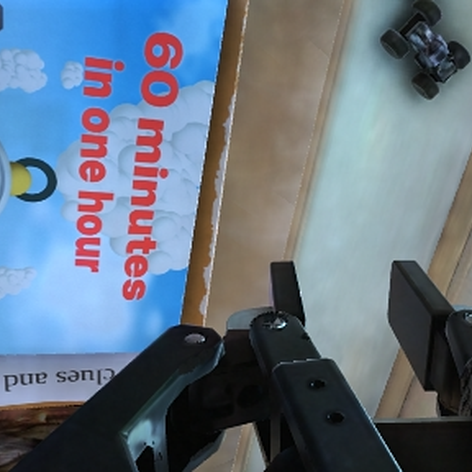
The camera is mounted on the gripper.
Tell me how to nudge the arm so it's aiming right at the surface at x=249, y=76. Left 2.6 cm, then up 5.3 cm
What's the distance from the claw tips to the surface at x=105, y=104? ~13.3 cm
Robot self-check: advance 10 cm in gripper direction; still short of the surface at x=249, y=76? Yes
